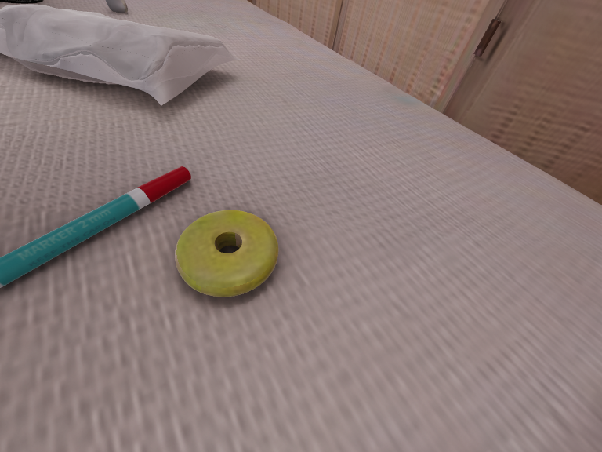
The white bag seen at x=113, y=64 is how far from the camera in centimetres?
about 27.4 cm
How far from the camera would you say the spot at pixel x=258, y=250 is in centimetres?
about 16.5 cm
If you measured straight from the teal marker seen at x=20, y=266 to the white bag seen at x=113, y=64 with a ruler, what would you get in centimetres?
about 24.7 cm
Please tell me the depth of the teal marker seen at x=20, y=266 as seen from the camera. Use centimetres.
about 14.2 cm
What depth does the camera see the yellow-green ring disc seen at x=256, y=246 at in centimetres?
about 16.7 cm
